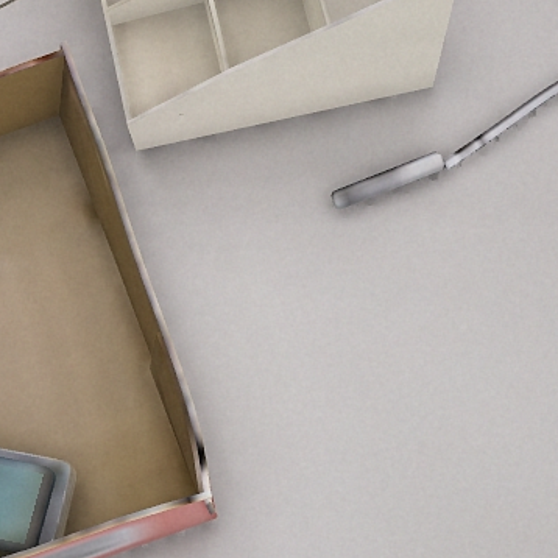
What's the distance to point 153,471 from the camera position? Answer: 73.1 cm.
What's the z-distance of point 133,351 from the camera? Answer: 75.0 cm.
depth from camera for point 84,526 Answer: 72.5 cm.
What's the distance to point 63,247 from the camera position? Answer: 76.9 cm.
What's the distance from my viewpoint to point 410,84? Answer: 77.9 cm.
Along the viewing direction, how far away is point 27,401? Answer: 74.5 cm.
